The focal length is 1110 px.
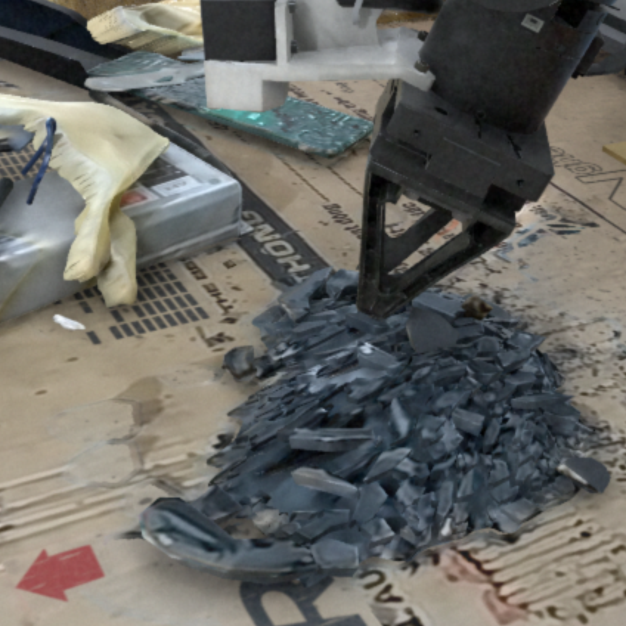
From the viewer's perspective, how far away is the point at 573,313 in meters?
0.588

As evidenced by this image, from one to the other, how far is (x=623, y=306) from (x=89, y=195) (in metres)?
0.289

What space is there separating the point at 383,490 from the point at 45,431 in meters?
0.147

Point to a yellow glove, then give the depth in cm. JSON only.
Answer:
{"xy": [80, 143], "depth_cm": 55.0}

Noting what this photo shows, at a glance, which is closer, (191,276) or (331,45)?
(331,45)

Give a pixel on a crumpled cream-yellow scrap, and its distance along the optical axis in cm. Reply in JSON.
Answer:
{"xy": [143, 24], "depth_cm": 82.9}

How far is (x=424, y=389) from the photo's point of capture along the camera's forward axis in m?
0.466

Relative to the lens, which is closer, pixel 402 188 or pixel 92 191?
pixel 402 188

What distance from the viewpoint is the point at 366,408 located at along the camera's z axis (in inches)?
18.35

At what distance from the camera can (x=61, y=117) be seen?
1.837 ft

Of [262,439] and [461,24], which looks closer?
[461,24]

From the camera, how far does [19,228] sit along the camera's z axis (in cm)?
54.6

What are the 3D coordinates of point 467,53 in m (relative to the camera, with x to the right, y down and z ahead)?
(0.058, -0.097, 0.411)

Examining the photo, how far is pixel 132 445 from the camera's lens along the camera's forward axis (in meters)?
0.469

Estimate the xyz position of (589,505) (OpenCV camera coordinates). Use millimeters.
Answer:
(115, 80, 461)

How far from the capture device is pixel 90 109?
1.925 feet

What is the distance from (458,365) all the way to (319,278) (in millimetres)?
123

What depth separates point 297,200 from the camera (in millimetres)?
672

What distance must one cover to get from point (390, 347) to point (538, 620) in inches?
5.68
